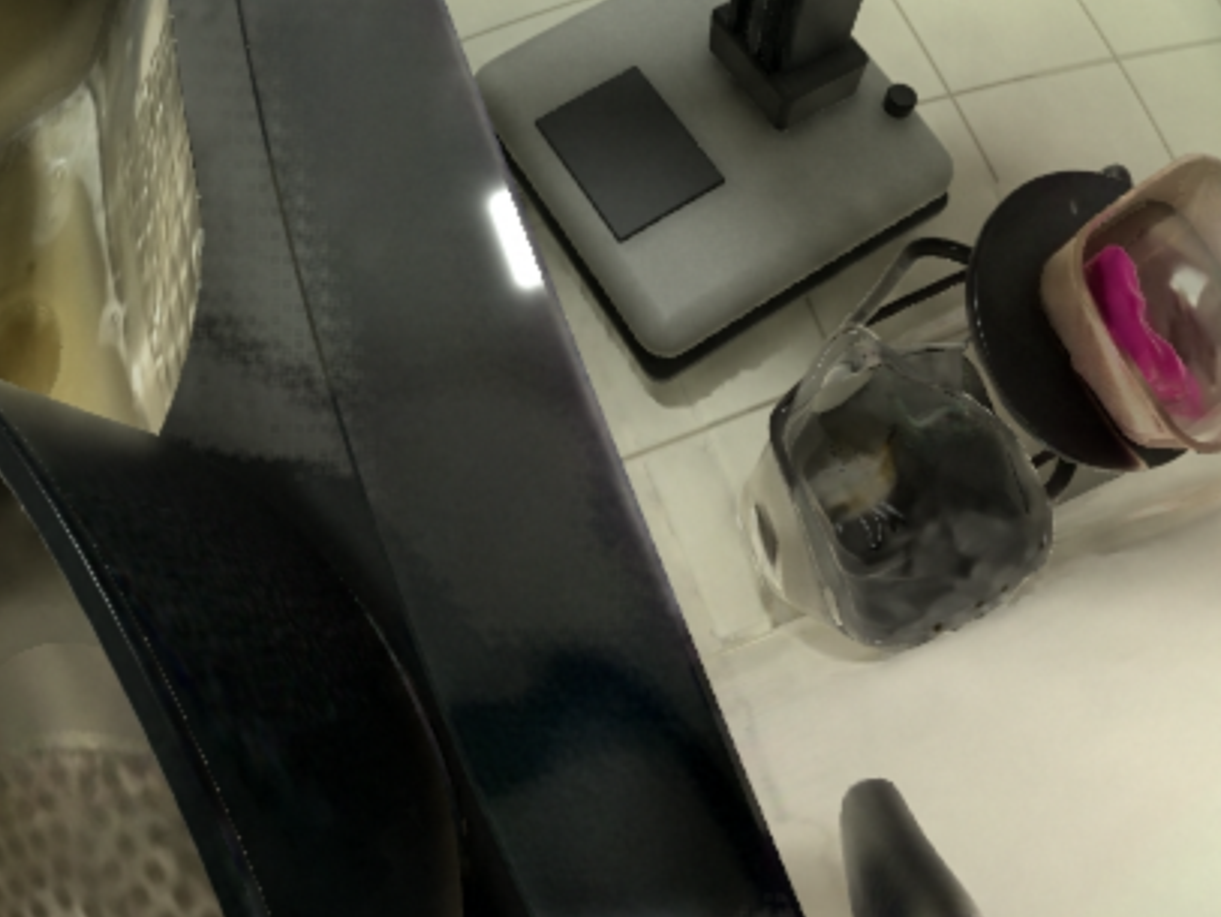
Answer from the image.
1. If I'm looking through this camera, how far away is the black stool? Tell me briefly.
The depth of the black stool is 689 mm.
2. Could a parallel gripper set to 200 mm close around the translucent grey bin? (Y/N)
N.
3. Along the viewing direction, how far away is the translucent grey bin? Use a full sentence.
The camera is separated from the translucent grey bin by 742 mm.
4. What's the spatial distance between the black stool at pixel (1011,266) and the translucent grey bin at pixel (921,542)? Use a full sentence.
In the real scene, the black stool at pixel (1011,266) and the translucent grey bin at pixel (921,542) are separated by 265 mm, point to point.
